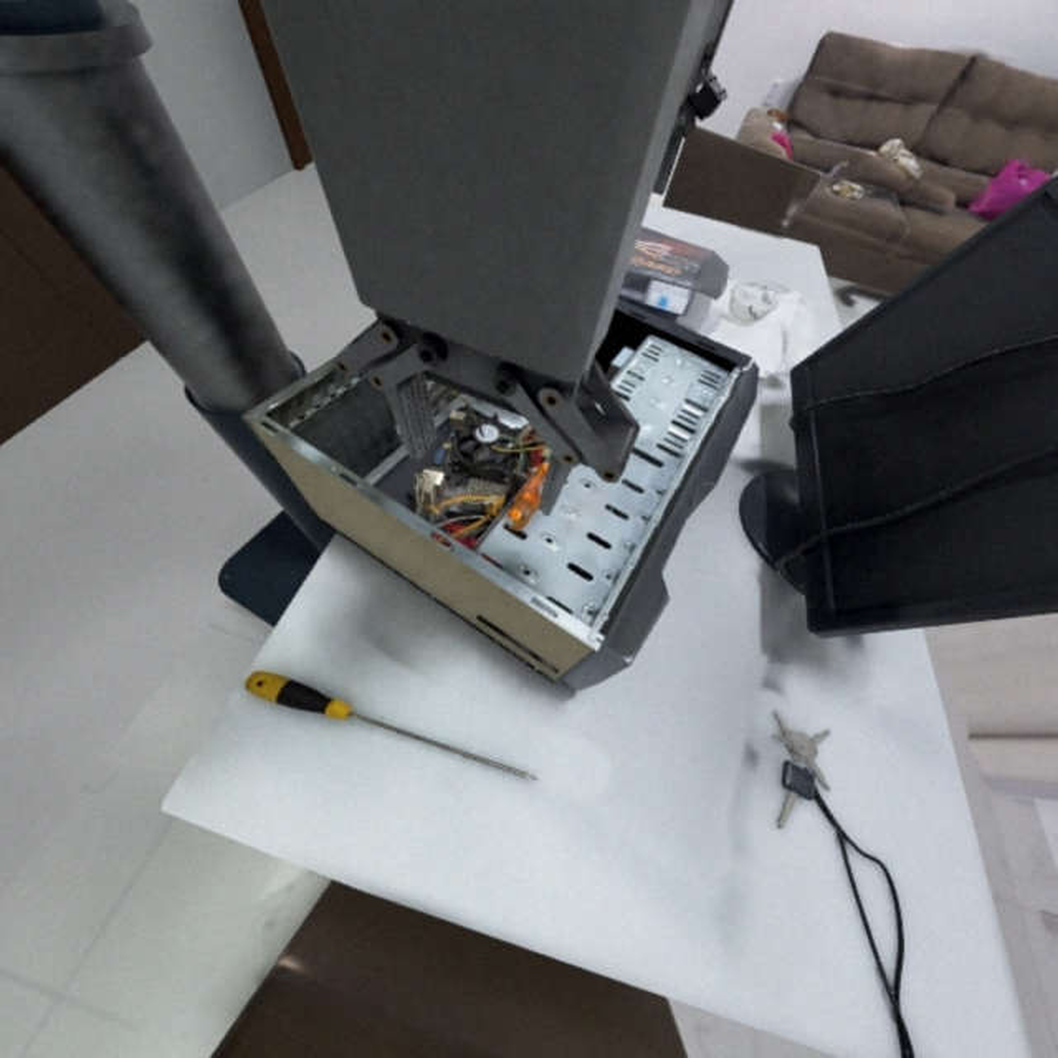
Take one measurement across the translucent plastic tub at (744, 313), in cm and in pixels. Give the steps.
Physical size ≈ 10.2 cm
Opposite edges: (729, 302), (778, 302)
Size in the image = 778 - 729 = 49 px
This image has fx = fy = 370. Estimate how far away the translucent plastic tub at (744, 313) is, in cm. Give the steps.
Depth = focal length * physical size / size in the image = 370 * 10.2 / 49 = 77.0 cm
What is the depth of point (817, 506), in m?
0.458
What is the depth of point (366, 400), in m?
0.451
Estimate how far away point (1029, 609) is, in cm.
26.8
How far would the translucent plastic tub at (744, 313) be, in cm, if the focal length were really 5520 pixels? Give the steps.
Depth = focal length * physical size / size in the image = 5520 * 10.2 / 49 = 1149.1 cm
